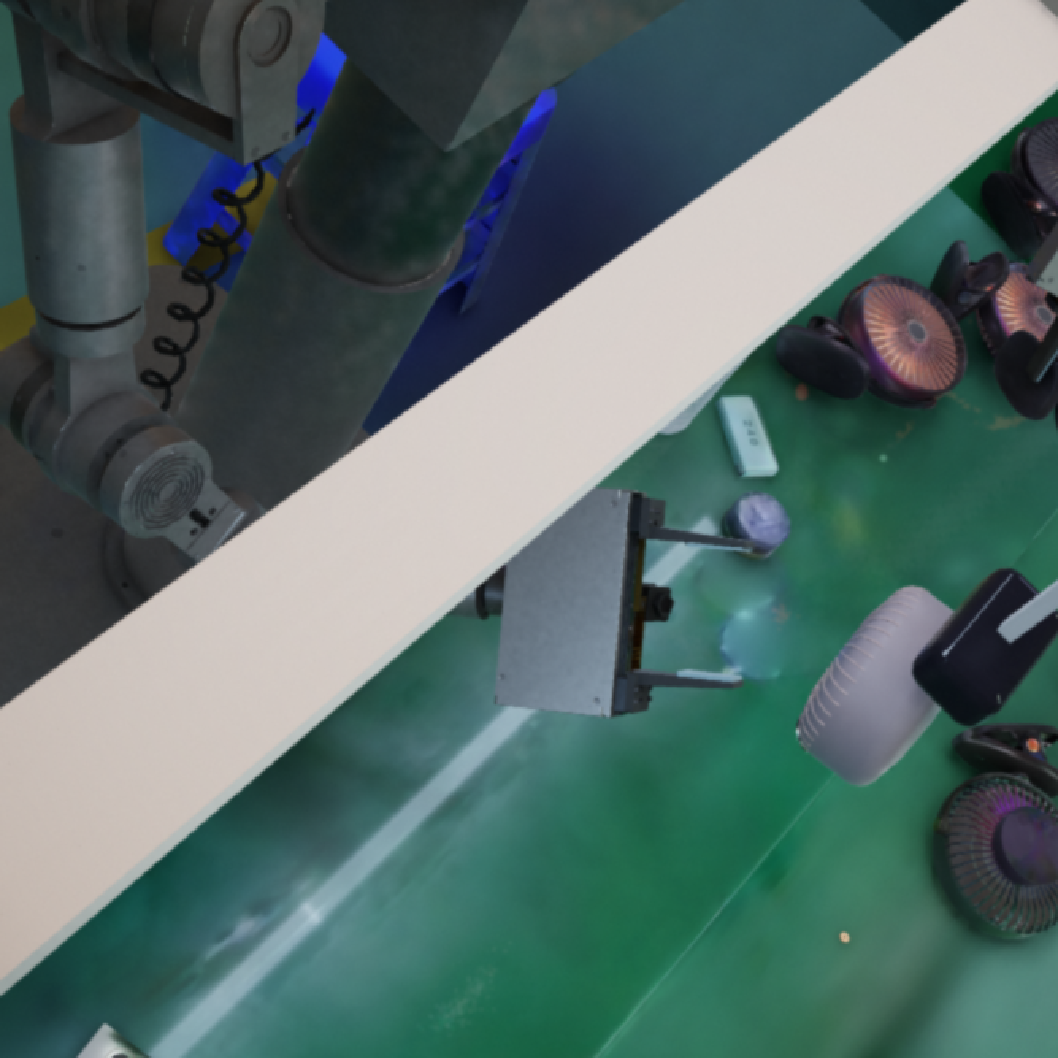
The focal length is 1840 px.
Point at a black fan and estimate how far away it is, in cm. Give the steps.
Location: (1031, 881)
Opposite edges: (986, 725), (1019, 938)
Span in the image = sqrt((1019 - 986)^2 + (938 - 725)^2) = 216 px
Actual span ≈ 20.2 cm
Distance = focal length * actual span / span in the image = 1840 * 20.2 / 216 = 172.1 cm
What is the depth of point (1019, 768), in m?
1.79
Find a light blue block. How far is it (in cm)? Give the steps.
Location: (755, 451)
Opposite edges: (734, 396), (760, 475)
Span in the image = sqrt((760 - 734)^2 + (475 - 396)^2) = 83 px
Actual span ≈ 9.1 cm
Distance = focal length * actual span / span in the image = 1840 * 9.1 / 83 = 201.7 cm
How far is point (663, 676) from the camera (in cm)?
121.2
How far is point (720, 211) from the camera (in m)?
0.76
